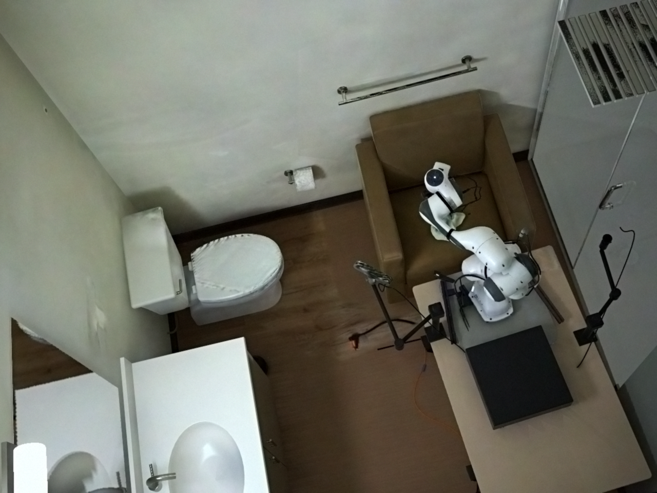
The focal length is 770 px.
Please compare the surface at (173, 492) and the surface at (35, 243) and say which is nearer to the camera.
Answer: The surface at (35, 243) is nearer the lens.
Find the distance between the surface at (202, 159) and the camera.
Answer: The camera is 402 cm from the surface at (202, 159).
Please report the distance between the lens and the surface at (228, 29).
Answer: 321 cm.
Find the depth of the surface at (111, 163).
Answer: 388 cm.
